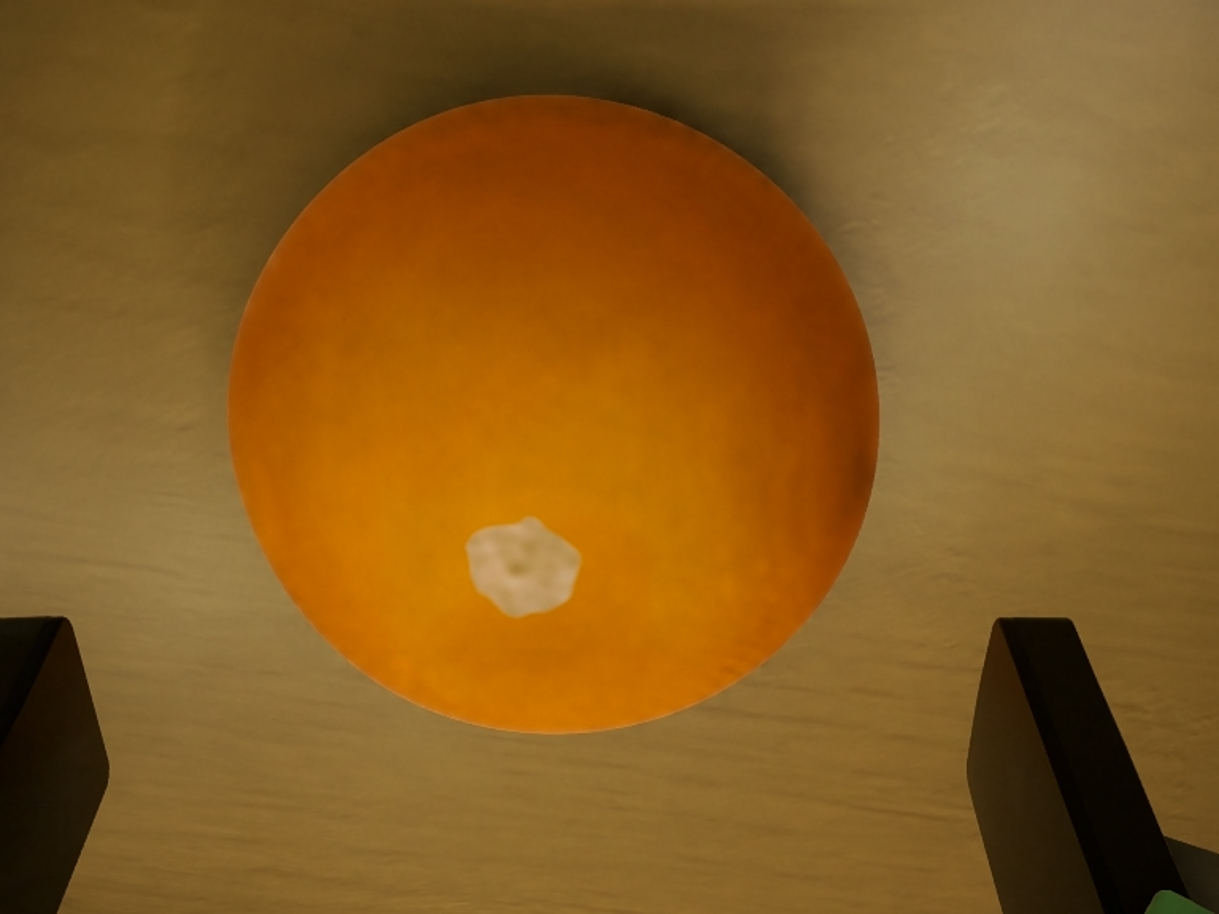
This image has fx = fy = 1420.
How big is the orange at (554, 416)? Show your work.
Real span ~ 7.0 cm
Edges: (325, 187), (783, 645)
Apparent span = sqrt((783 - 325)**2 + (645 - 187)**2) = 648 px
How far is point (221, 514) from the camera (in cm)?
21.3
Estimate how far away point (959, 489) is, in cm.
21.0
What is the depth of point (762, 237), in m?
0.146
